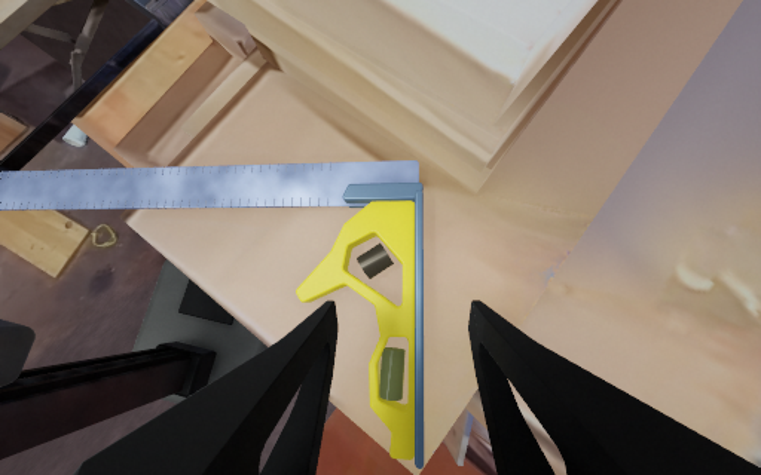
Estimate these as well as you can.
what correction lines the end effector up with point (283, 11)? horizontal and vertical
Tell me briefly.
Before approaching point (283, 11), the arm must first move 52 mm left and 101 mm up.
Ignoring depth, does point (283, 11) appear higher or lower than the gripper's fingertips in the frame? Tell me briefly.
Point (283, 11) is higher in the frame.
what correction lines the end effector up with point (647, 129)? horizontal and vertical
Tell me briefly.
Before approaching point (647, 129), the arm must first move 135 mm right and 50 mm up.
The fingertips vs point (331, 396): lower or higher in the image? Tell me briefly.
The fingertips are higher in the image.
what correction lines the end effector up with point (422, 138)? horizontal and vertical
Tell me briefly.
Before approaching point (422, 138), the arm must first move 10 mm right and 50 mm up.
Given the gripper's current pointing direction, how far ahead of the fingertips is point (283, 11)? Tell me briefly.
Along the gripper's pointing direction, point (283, 11) lies ahead of the fingertips by 69 mm.
